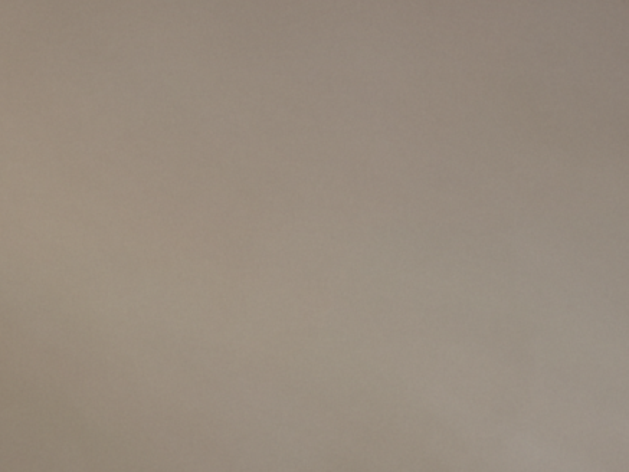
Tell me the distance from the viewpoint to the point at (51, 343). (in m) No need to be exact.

The depth is 0.16 m.

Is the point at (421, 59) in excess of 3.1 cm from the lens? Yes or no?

yes

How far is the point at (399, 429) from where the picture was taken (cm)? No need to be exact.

Estimated at 13 cm.

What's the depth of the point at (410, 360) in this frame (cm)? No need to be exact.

12 cm or so.

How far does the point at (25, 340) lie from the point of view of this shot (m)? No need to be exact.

The camera is 0.16 m from the point at (25, 340).

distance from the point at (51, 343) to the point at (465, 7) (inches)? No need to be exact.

approx 4 in

